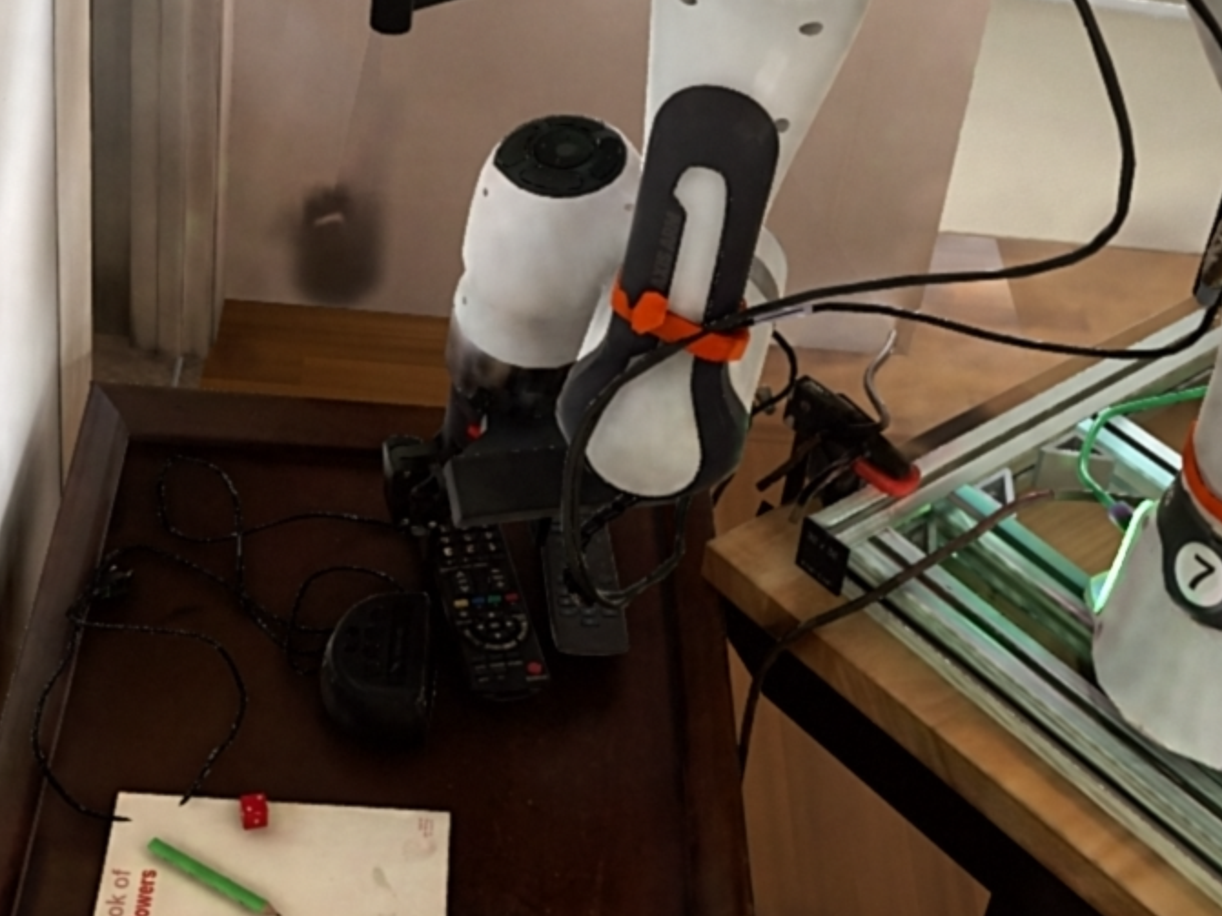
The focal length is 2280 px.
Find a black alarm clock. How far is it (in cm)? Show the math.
Position in the image: (374, 660)
Edge pixels: (377, 595), (377, 744)
Size in pixels = 744 - 595 = 149 px
Real size ≈ 9.4 cm
Distance = focal length * real size / size in pixels = 2280 * 9.4 / 149 = 143.8 cm
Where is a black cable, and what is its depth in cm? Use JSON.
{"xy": [112, 578], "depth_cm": 141.2}
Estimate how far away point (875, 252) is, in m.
2.787
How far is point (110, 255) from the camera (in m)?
2.651
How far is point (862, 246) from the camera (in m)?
2.782
